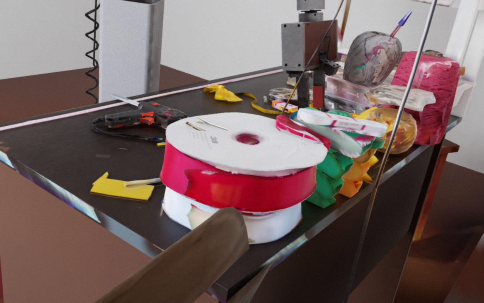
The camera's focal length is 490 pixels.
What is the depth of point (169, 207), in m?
0.566
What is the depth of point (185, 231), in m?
0.540
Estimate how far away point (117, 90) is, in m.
1.334
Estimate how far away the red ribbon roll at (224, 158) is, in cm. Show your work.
True size ≈ 17.0 cm
Edges: (165, 149), (316, 174)
Size in the image = √((316 − 165)² + (174 − 149)²) = 153 px
Distance = focal length × true size ÷ size in the image = 490 × 17.0 ÷ 153 = 54.4 cm
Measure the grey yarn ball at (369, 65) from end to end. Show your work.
True size ≈ 11.7 cm
Edges: (363, 85), (381, 32)
Size in the image = √((381 − 363)² + (85 − 32)²) = 56 px
